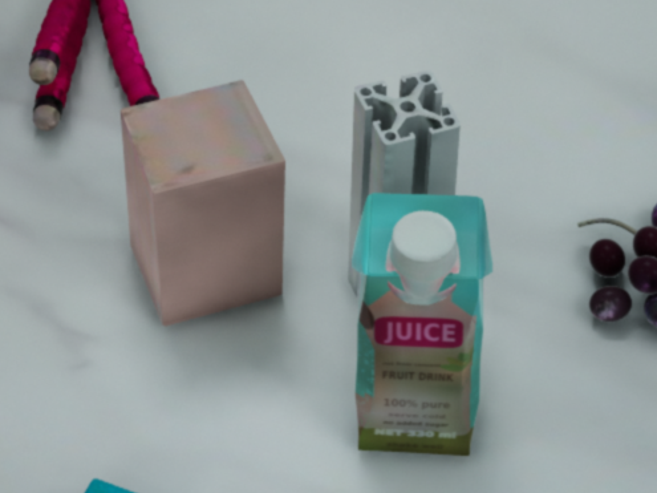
farther from viewpoint the pink mini tripod at (61,12) vs the drink carton at (398,330):
The pink mini tripod
the pink mini tripod at (61,12) → the drink carton at (398,330) length:
32cm
greater camera distance (point (126,37), the pink block at (179,226)):
Point (126,37)
point (140,411) distance from viewpoint:
98cm
point (607,451) z-depth:
97cm
